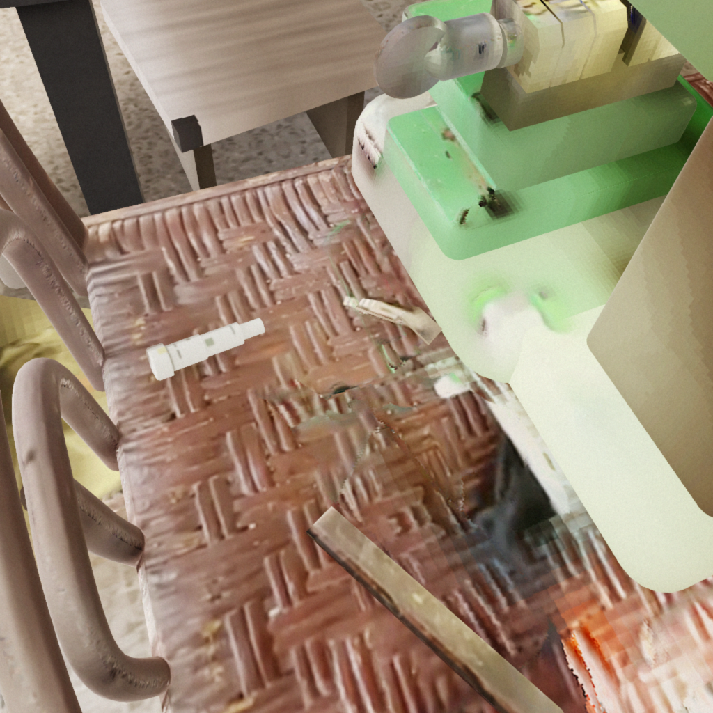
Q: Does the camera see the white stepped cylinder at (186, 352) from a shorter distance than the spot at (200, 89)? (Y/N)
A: Y
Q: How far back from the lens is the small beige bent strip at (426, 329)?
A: 15.5 inches
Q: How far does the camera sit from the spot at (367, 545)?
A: 12.8 inches
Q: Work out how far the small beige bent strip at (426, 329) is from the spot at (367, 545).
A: 4.8 inches
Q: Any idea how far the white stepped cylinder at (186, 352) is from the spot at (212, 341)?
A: 0.5 inches
